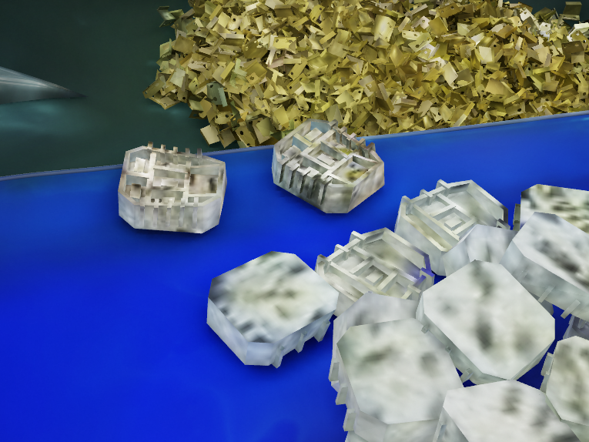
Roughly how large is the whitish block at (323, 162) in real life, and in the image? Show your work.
Physical size ≈ 5.0 cm
Opposite edges: (282, 138), (374, 191)
Size in the image = sqrt((374 - 282)^2 + (191 - 138)^2) = 106 px
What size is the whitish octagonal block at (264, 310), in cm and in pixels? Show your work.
Physical size ≈ 4.9 cm
Opposite edges: (227, 345), (311, 268)
Size in the image = sqrt((311 - 227)^2 + (345 - 268)^2) = 114 px
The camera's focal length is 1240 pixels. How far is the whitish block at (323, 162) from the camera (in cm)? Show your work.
Distance from the camera = focal length * physical size / size in the image = 1240 * 5.0 / 106 = 58.5 cm
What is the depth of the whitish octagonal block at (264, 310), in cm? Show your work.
Distance from the camera = focal length * physical size / size in the image = 1240 * 4.9 / 114 = 53.3 cm
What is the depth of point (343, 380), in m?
0.45
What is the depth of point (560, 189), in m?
0.57
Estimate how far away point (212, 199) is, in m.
0.55
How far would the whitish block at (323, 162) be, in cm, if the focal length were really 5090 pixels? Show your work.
Distance from the camera = focal length * physical size / size in the image = 5090 * 5.0 / 106 = 240.1 cm
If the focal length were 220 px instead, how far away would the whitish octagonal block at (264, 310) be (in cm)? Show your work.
Distance from the camera = focal length * physical size / size in the image = 220 * 4.9 / 114 = 9.5 cm
